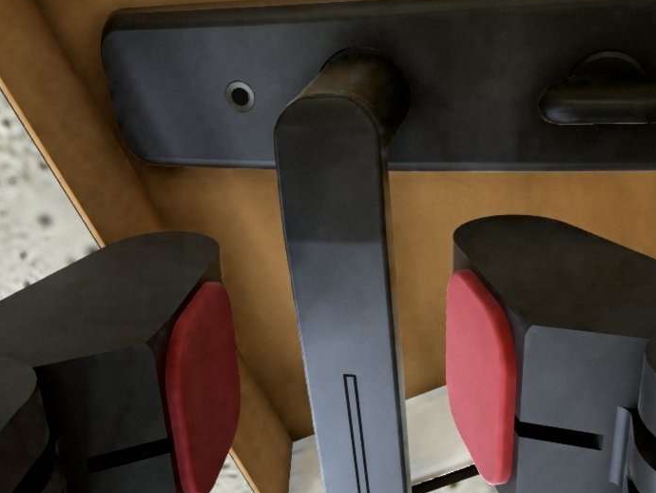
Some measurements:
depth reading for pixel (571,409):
112 mm
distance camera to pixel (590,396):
110 mm
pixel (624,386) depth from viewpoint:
107 mm
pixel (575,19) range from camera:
148 mm
